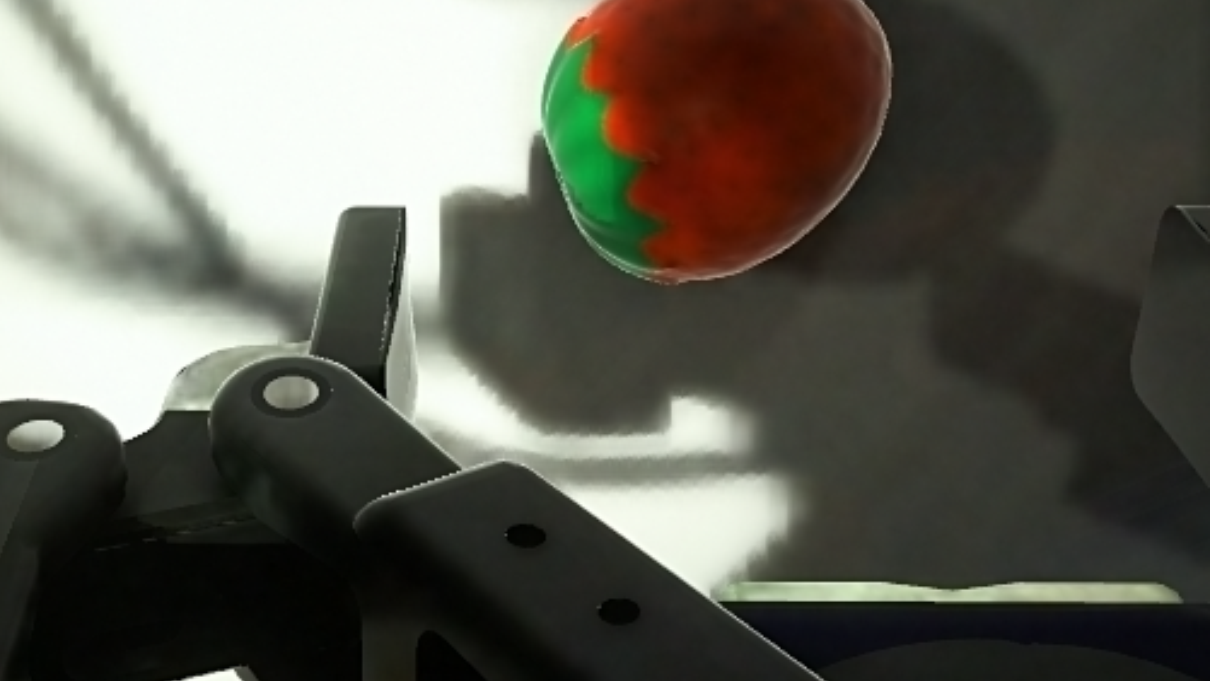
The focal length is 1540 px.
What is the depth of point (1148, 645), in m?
0.093
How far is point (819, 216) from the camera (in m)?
0.207
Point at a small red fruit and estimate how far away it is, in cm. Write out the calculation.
Pixel: (730, 109)
Edges: (560, 182), (883, 33)
Size in pixels = √((883 − 560)² + (182 − 33)²) = 356 px
True size ≈ 4.6 cm
Distance from the camera = focal length × true size / size in pixels = 1540 × 4.6 / 356 = 19.9 cm
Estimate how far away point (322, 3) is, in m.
0.231
